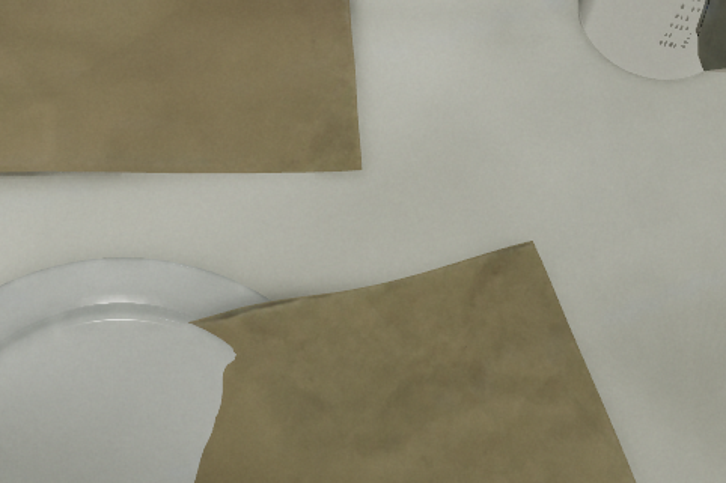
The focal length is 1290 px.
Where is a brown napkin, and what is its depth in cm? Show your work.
Location: (399, 470)
Endpoints: (197, 469), (585, 363)
Apparent size = √((585 - 197)² + (469 - 363)²) = 402 px
Physical size ≈ 15.3 cm
Depth = focal length · physical size / apparent size = 1290 · 15.3 / 402 = 49.1 cm
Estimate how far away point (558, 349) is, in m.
0.494
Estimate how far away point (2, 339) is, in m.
0.470
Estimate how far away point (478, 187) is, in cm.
52.2
